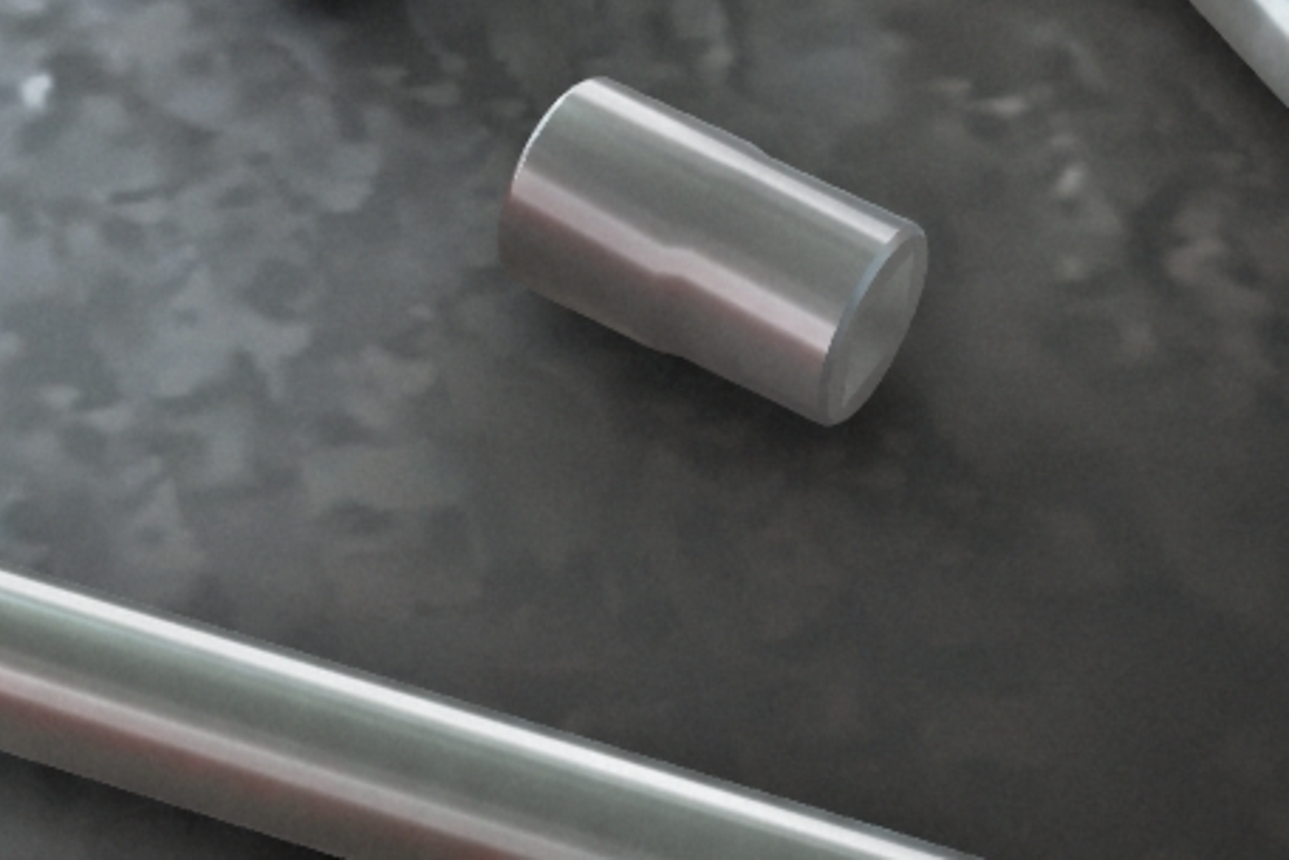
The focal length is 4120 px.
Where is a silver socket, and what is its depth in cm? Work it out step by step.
Location: (775, 298)
Edges: (520, 158), (901, 341)
Span in the image = √((901 - 520)² + (341 - 158)²) = 423 px
True span ≈ 4.3 cm
Depth = focal length × true span / span in the image = 4120 × 4.3 / 423 = 41.9 cm
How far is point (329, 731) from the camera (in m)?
0.364
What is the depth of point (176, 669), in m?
0.368
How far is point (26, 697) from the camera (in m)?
0.370
